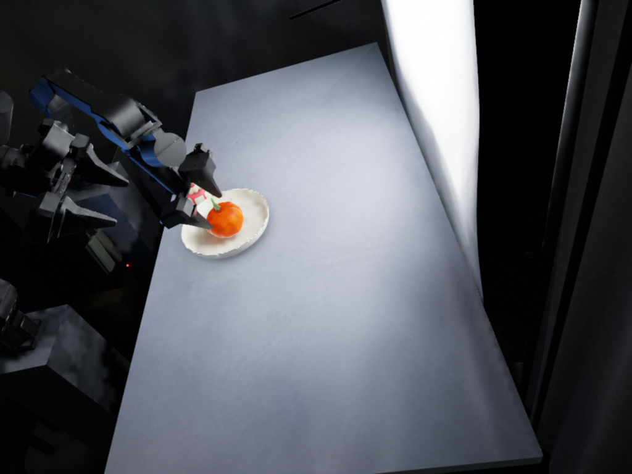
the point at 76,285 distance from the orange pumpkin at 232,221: 690 mm
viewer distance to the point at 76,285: 1366 mm
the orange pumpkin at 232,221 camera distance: 956 mm
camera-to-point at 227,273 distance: 924 mm
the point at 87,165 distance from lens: 715 mm
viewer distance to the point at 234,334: 820 mm
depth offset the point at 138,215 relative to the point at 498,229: -427 mm
